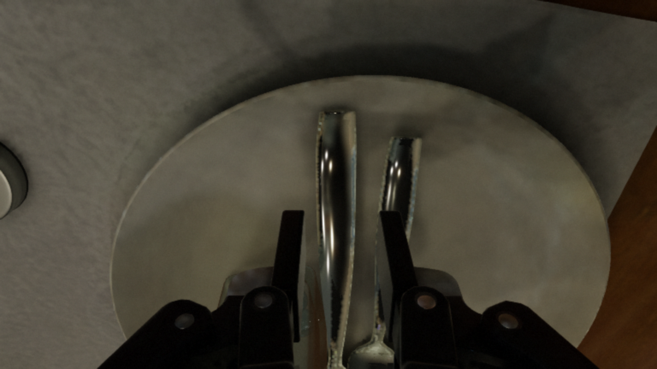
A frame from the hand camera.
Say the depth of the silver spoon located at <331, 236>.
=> 7.5 in
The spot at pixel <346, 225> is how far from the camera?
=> 7.5 in
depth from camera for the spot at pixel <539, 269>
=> 8.5 in
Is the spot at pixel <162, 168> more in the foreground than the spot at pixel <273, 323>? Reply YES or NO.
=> NO
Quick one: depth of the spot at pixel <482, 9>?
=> 6.6 in
